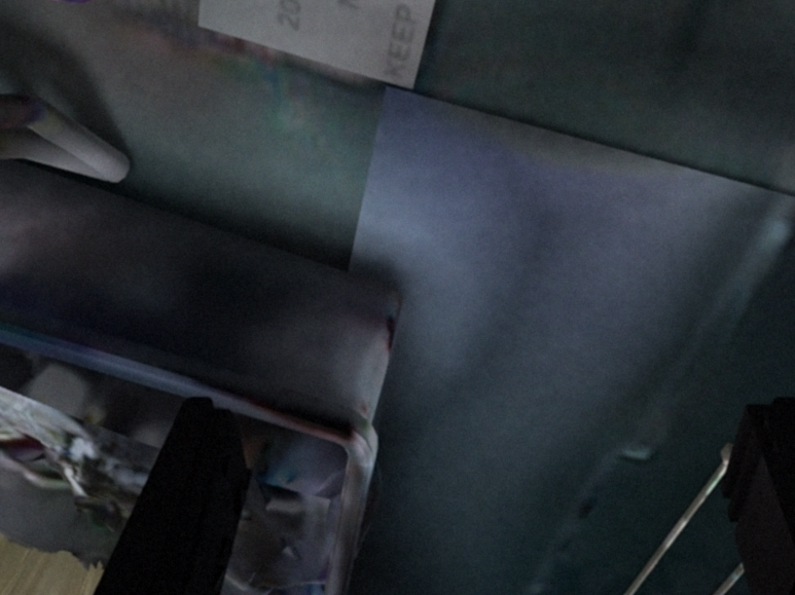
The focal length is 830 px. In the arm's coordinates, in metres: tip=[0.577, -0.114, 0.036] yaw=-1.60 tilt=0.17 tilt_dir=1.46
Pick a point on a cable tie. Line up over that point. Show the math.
Cable tie: at (655, 557)
Spot straight below the gripper: (561, 120)
Gap right in the picture ≈ 0.041 m
Gap up in the picture ≈ -0.144 m
Picture right, in the arm's axes = (cos(yaw), sin(yaw)) = (cos(-1.60), sin(-1.60)) = (-0.029, -1.000)
Picture up, in the arm's axes = (-sin(yaw), cos(yaw)) = (1.000, -0.029)
Move = gap right × picture right + gap up × picture up = 0.041 × (-0.029, -1.000) + (-0.144) × (1.000, -0.029) = (-0.145, -0.037) m
Goal = tip + move = (0.577, -0.114) + (-0.145, -0.037) = (0.432, -0.151) m
Distance to move = √((-0.145)² + (-0.037)²) = 0.150 m
Lined up before the move (within 0.02 m)? 0.150 ≥ 0.02, so no
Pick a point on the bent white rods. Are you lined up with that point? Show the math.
Bent white rods: at (16, 122)
Spot straight below the gripper: (561, 120)
Gap right in the picture ≈ -0.112 m
Gap up in the picture ≈ 0.004 m
Picture right, in the arm's axes = (cos(yaw), sin(yaw)) = (cos(-1.60), sin(-1.60)) = (-0.029, -1.000)
Picture up, in the arm's axes = (-sin(yaw), cos(yaw)) = (1.000, -0.029)
Move = gap right × picture right + gap up × picture up = -0.112 × (-0.029, -1.000) + 0.004 × (1.000, -0.029) = (0.007, 0.112) m
Goal = tip + move = (0.577, -0.114) + (0.007, 0.112) = (0.584, -0.002) m
Distance to move = √(0.007² + 0.112²) = 0.112 m
Lined up (within 0.02 m)? 0.112 ≥ 0.02, so no
